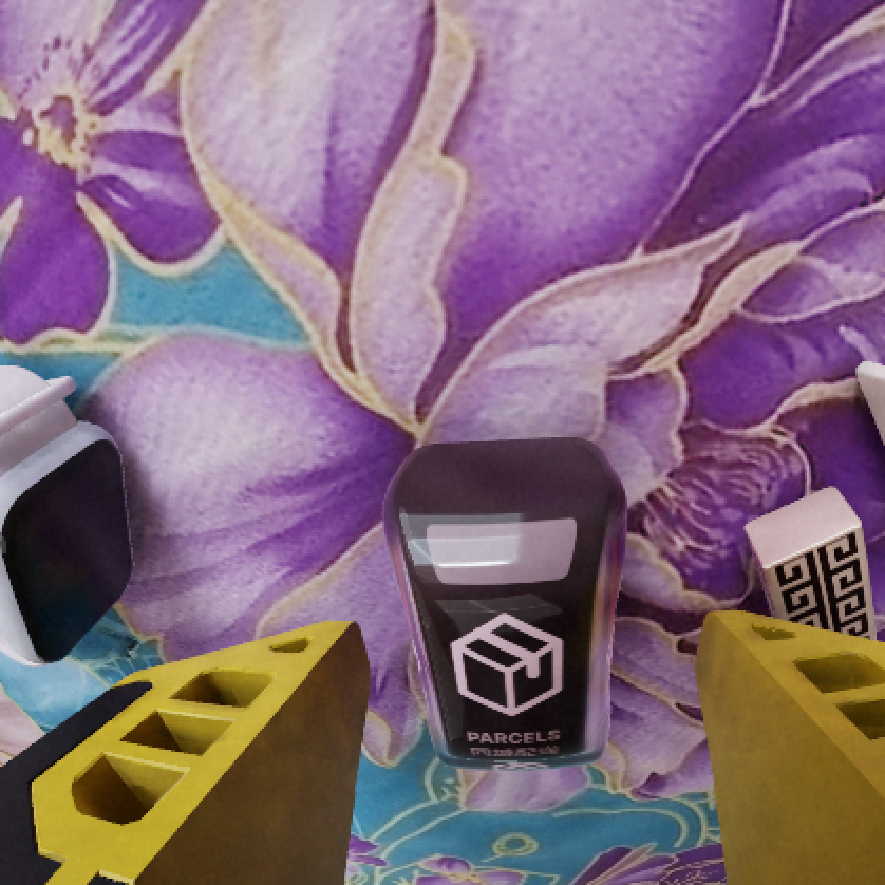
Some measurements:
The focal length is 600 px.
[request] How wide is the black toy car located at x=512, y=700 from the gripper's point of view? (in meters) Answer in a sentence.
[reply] The span of the black toy car located at x=512, y=700 from edge to edge is 0.030 metres.
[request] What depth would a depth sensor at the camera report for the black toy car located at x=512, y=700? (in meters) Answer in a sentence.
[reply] From the viewpoint of this photo, the black toy car located at x=512, y=700 is 0.077 metres away.
